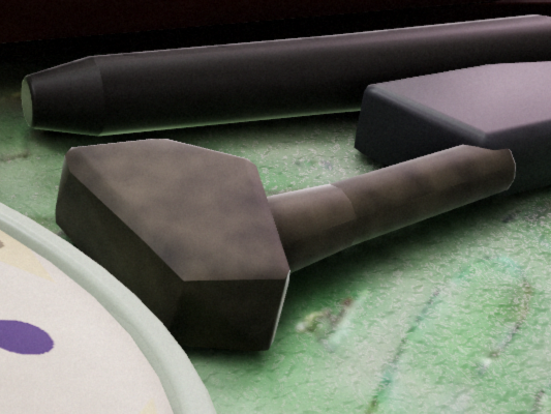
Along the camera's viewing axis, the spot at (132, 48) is 37.0cm out.
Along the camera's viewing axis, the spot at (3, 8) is 32.8cm out.
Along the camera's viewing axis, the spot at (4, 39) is 33.4cm out.
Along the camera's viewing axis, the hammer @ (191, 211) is 28.4cm out.
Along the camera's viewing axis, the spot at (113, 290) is 11.1cm out.
